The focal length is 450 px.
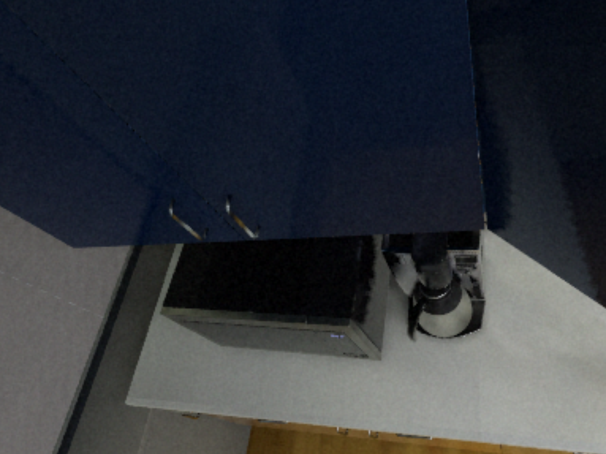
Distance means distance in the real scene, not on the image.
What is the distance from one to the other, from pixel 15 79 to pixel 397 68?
1.498 ft

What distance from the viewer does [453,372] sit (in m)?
1.143

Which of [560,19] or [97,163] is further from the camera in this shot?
[97,163]

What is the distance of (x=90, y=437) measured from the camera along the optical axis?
1607 millimetres

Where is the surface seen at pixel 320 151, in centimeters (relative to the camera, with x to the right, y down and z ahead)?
(2.4, -10.0, 58.9)

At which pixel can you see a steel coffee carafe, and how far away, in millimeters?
(437, 314), 1080 millimeters

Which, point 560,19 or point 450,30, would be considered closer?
point 560,19

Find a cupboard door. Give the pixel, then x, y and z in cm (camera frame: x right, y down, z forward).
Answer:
[0, 138], at (-43.9, -13.0, 68.4)

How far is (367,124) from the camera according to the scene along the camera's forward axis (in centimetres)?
52.9

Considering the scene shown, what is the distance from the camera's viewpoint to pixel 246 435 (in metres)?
2.119

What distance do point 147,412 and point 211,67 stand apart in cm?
140.9

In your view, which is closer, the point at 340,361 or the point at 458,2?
the point at 458,2

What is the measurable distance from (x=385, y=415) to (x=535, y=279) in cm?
53.8

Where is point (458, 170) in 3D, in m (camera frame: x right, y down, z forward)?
(0.204, -0.075, 0.577)

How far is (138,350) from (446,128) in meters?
1.538

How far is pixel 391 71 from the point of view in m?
0.455

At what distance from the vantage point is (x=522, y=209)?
0.562 metres

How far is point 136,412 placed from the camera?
5.209 feet

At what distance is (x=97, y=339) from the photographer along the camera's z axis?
1755 mm
